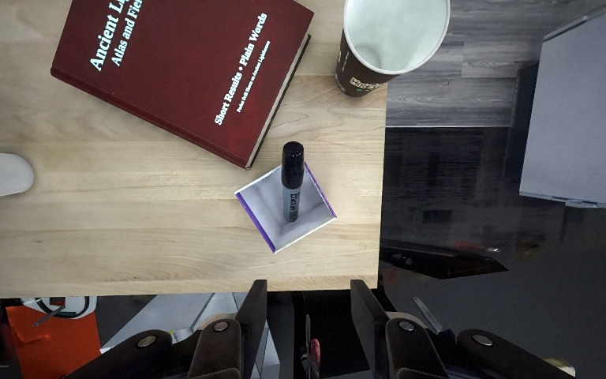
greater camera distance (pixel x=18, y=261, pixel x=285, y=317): pixel x=285, y=317
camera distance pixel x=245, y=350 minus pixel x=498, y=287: -123.5 cm
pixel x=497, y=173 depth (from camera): 118.7 cm
